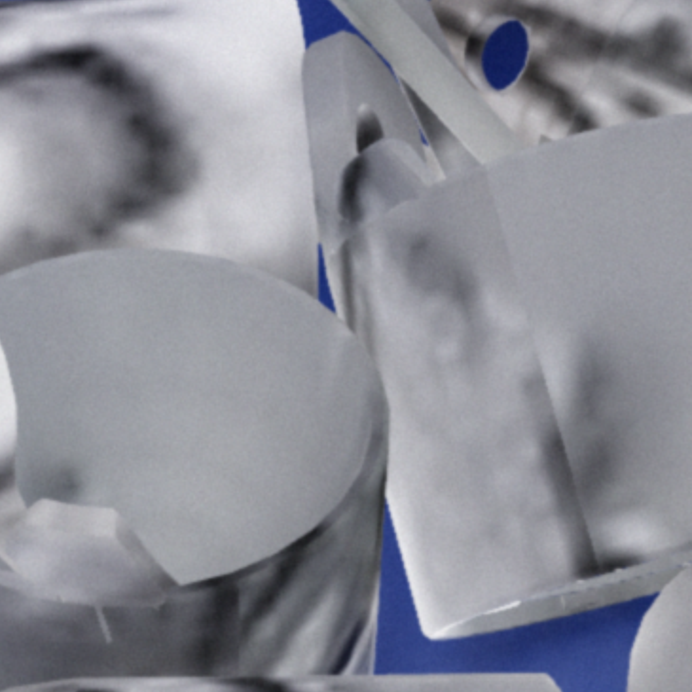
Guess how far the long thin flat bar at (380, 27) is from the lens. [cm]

46.8 centimetres

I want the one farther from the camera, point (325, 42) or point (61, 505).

point (325, 42)

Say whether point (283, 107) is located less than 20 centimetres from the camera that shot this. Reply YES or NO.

NO

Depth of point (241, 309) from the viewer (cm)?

44.6 centimetres

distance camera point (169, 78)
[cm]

46.2 centimetres

